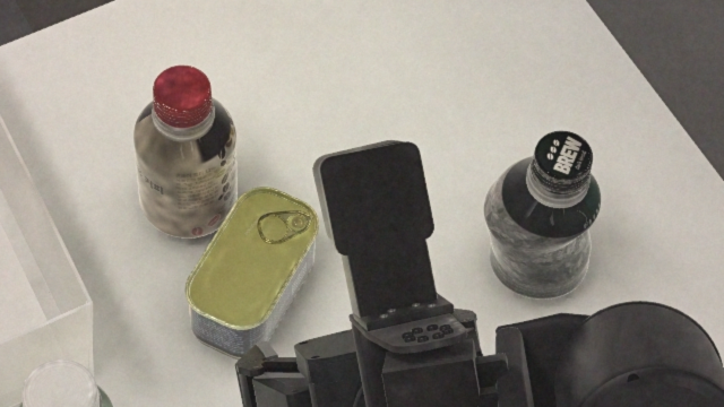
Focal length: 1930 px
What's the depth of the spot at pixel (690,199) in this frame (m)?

Approximately 1.31 meters.

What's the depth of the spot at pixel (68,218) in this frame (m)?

Approximately 1.28 meters.

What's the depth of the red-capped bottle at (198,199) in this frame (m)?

Approximately 1.23 meters.

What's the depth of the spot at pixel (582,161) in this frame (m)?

Approximately 1.16 meters.

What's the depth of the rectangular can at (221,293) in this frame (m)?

Approximately 1.20 meters.

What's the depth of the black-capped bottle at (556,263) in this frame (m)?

Approximately 1.22 meters.

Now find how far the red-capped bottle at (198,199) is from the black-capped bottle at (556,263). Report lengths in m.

Approximately 0.23 meters.

